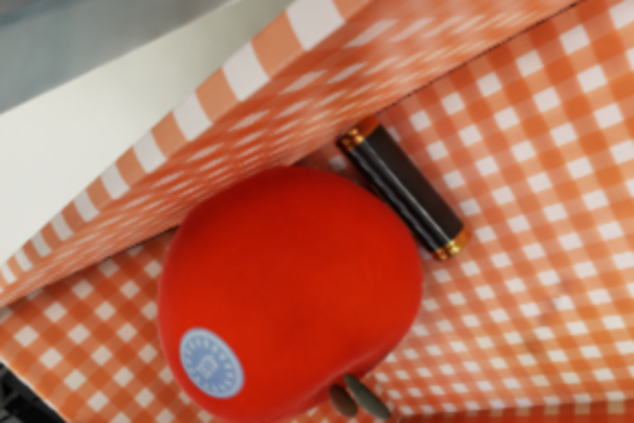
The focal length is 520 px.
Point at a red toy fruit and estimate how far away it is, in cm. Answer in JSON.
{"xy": [275, 312], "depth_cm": 12.6}
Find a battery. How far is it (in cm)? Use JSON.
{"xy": [356, 141], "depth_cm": 14.9}
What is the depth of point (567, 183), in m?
0.142
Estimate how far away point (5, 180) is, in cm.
29.0
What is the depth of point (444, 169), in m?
0.157
